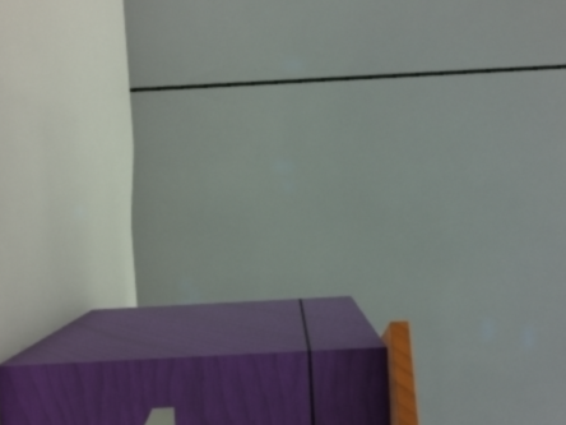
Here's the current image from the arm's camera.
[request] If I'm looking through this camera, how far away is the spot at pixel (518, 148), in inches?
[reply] Approximately 18.3 inches.
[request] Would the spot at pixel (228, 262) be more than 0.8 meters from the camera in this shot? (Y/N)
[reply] N.
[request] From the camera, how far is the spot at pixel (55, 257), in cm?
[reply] Approximately 28.4 centimeters.
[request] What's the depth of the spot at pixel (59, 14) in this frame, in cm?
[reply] Approximately 31.2 centimeters.
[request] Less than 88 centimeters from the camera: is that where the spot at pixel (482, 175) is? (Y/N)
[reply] Y.
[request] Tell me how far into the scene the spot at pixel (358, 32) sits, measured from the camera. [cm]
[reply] Approximately 46.1 centimeters.
